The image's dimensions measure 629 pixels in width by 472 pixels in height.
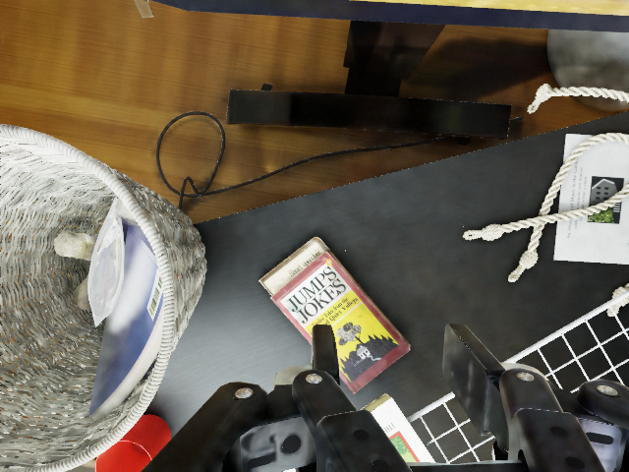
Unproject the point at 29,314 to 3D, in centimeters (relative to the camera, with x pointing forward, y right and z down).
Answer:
(50.3, -33.3, 9.2)

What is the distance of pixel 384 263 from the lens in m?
0.613

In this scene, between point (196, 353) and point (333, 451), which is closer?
point (333, 451)

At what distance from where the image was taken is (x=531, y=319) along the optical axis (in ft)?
2.023

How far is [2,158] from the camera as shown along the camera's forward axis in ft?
1.287

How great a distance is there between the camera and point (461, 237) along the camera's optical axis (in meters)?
0.610

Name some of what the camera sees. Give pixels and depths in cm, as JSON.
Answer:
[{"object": "beige rope", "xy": [531, 256], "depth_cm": 59.1}, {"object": "black cable", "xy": [217, 165], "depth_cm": 104.8}, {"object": "yellow paperback book", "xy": [364, 349], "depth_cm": 59.1}, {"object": "white wire rack", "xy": [543, 342], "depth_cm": 42.7}]

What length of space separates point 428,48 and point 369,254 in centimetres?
41.8

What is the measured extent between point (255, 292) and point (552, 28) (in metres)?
0.468

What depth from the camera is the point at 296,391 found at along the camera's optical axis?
112mm

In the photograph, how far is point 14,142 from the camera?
35.4 centimetres

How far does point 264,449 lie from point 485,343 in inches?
22.93

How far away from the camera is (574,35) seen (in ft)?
3.029

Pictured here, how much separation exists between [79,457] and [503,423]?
1.140 feet

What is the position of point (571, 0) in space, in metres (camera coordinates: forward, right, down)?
(0.331, 0.198, -0.181)

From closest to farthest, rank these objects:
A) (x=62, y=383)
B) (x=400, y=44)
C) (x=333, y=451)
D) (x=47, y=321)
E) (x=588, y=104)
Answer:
(x=333, y=451)
(x=62, y=383)
(x=47, y=321)
(x=400, y=44)
(x=588, y=104)

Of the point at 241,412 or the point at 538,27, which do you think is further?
the point at 538,27

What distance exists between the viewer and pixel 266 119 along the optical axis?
0.972m
